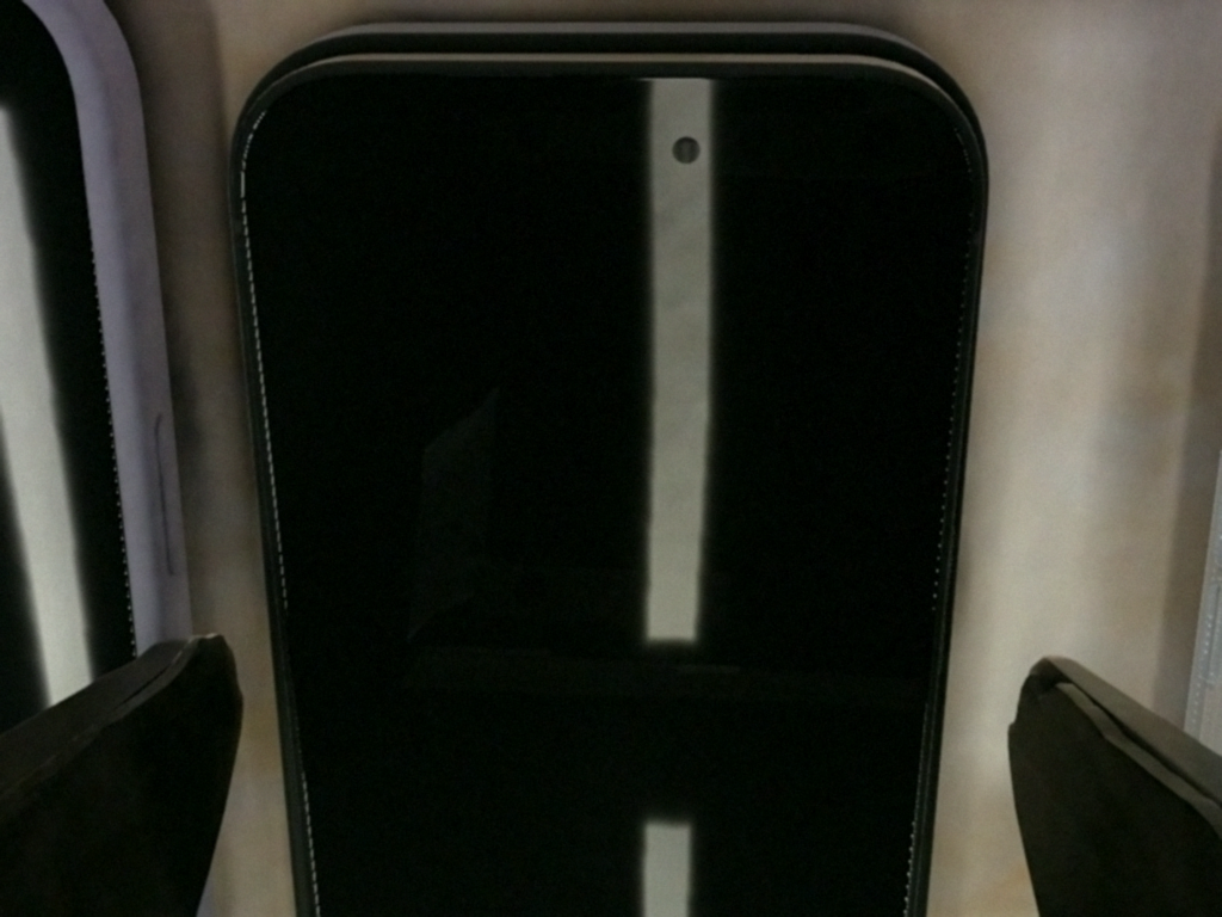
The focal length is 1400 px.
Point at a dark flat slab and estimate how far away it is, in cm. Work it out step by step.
Location: (736, 494)
Endpoints: (264, 485), (956, 485)
Span in the image = 956 - 264 = 692 px
True span ≈ 7.0 cm
Depth = focal length × true span / span in the image = 1400 × 7.0 / 692 = 14.2 cm
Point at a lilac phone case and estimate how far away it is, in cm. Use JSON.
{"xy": [139, 389], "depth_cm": 14.4}
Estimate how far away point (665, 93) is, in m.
0.127
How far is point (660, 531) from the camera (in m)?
0.143
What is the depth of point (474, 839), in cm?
16.0
